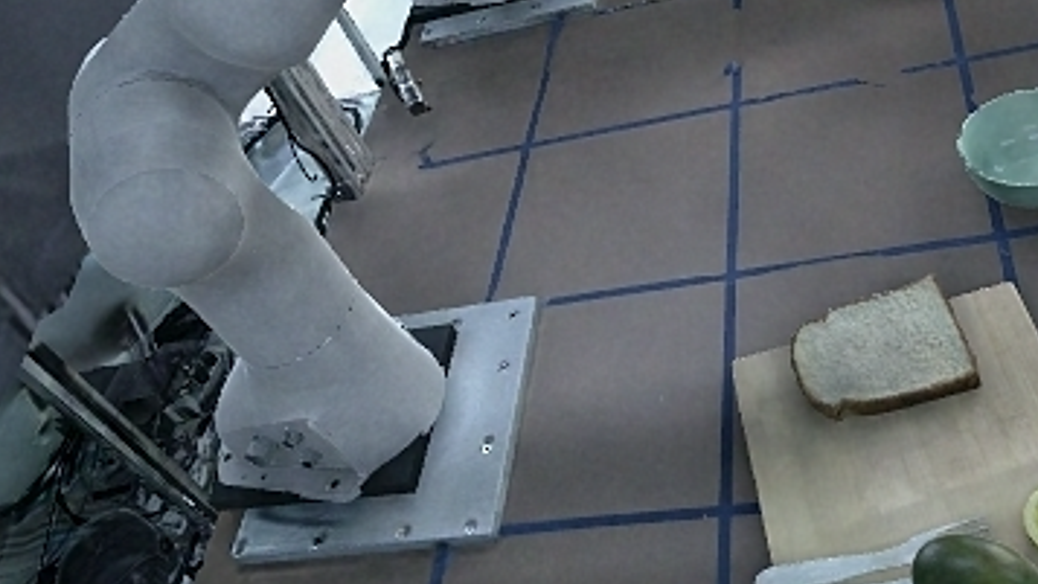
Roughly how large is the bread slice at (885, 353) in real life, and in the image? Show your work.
Actual size ~ 13.4 cm
Edges: (797, 382), (961, 329)
Size in the image = sqrt((961 - 797)**2 + (382 - 329)**2) = 172 px
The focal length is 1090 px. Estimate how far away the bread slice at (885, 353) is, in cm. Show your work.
Distance from the camera = focal length * actual size / size in the image = 1090 * 13.4 / 172 = 84.9 cm
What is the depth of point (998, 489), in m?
0.761
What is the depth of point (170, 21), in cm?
73.3
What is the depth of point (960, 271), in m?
0.926
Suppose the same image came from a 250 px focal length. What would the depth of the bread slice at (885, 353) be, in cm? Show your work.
Distance from the camera = focal length * actual size / size in the image = 250 * 13.4 / 172 = 19.5 cm
